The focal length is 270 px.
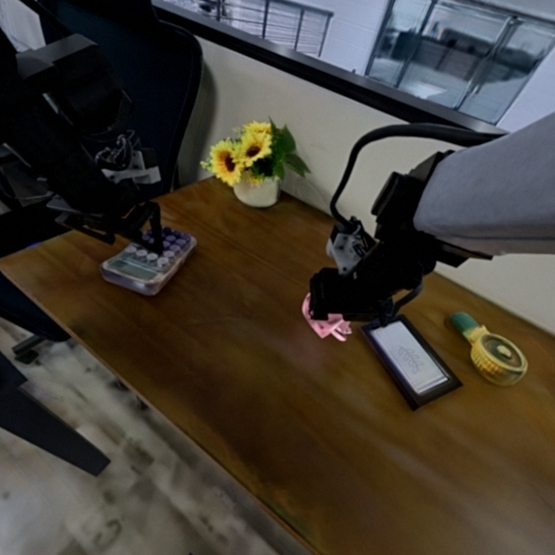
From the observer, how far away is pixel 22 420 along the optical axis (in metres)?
0.47

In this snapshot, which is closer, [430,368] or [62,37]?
[430,368]

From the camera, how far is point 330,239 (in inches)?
16.59

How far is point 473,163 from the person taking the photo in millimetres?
149

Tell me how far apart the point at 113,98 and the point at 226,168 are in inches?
14.12

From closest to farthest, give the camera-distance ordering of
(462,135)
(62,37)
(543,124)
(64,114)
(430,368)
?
(543,124) < (462,135) < (64,114) < (430,368) < (62,37)

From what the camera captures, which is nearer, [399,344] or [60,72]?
[60,72]

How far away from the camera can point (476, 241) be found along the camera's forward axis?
150 mm

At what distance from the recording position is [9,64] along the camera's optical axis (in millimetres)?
225

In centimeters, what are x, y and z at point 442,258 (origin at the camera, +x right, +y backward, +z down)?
(14.9, -24.0, -1.6)

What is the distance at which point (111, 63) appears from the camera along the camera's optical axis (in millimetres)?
803

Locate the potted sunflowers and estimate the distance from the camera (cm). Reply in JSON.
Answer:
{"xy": [255, 172], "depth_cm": 65.3}

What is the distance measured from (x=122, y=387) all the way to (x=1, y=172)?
0.78 m

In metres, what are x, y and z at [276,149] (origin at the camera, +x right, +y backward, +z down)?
(0.003, -0.658, -0.300)

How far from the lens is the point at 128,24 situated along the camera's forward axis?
2.340 feet

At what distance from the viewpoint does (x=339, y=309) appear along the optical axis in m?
0.34

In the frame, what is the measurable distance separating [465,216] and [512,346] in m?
0.50

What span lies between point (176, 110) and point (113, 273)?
0.54m
